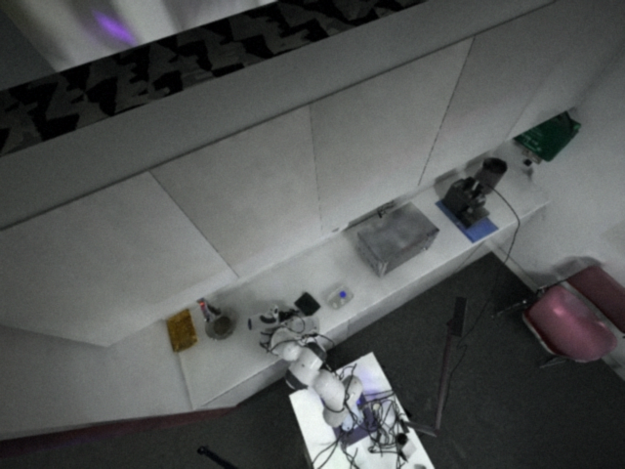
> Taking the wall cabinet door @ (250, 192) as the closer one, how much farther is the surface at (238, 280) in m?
1.00
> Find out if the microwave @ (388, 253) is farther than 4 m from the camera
no
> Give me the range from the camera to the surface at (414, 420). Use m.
2.21
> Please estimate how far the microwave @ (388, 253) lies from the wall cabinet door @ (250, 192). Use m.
1.09
